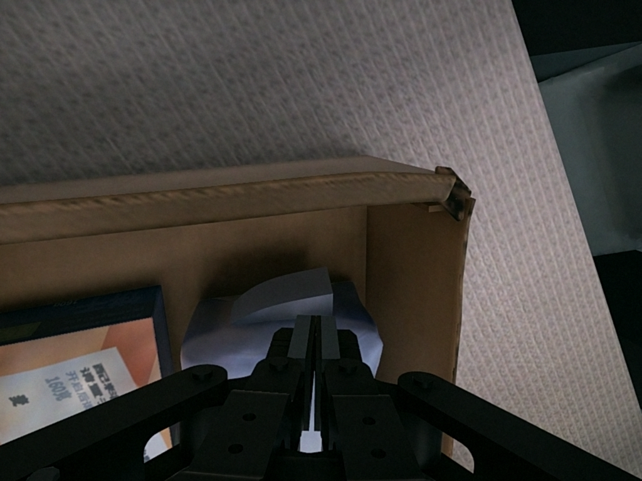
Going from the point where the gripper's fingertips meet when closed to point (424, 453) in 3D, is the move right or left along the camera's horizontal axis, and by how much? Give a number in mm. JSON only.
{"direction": "right", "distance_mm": 26}

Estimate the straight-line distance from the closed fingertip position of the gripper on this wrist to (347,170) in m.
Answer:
0.067

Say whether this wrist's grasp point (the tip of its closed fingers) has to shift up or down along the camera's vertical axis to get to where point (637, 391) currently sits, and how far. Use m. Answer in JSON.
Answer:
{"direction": "down", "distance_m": 0.162}

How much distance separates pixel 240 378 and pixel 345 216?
17.6 centimetres

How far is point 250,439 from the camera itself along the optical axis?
2.91 inches

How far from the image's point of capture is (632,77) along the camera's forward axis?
1.390 ft

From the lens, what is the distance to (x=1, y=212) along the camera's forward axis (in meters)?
0.130

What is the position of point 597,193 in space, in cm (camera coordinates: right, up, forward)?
(33.3, 5.7, 52.0)

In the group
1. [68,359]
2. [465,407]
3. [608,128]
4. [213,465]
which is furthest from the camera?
[608,128]

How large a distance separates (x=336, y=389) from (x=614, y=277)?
0.659 m

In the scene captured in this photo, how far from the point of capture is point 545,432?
0.087 m

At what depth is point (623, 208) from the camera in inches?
20.03

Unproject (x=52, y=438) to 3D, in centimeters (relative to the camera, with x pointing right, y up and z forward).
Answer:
(-5.0, -3.7, 8.0)

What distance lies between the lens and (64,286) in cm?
24.9

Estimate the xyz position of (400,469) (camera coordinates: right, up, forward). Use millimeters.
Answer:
(12, -36, 68)

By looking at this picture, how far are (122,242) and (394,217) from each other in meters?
0.156

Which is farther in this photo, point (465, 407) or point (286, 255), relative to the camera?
point (286, 255)

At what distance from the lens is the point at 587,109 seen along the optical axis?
0.468 meters

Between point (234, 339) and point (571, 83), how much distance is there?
1.512ft

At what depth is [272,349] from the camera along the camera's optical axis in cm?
13.2

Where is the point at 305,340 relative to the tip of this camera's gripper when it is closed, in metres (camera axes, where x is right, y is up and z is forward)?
(-0.003, 0.008, -0.020)

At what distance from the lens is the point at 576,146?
19.64 inches

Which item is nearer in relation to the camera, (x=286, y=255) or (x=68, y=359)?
(x=68, y=359)

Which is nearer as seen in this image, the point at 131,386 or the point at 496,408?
the point at 496,408

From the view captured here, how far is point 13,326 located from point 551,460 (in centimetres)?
25.2

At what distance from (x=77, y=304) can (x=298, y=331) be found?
0.172 metres

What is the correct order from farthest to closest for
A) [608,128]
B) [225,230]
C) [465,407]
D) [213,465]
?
[608,128]
[225,230]
[465,407]
[213,465]
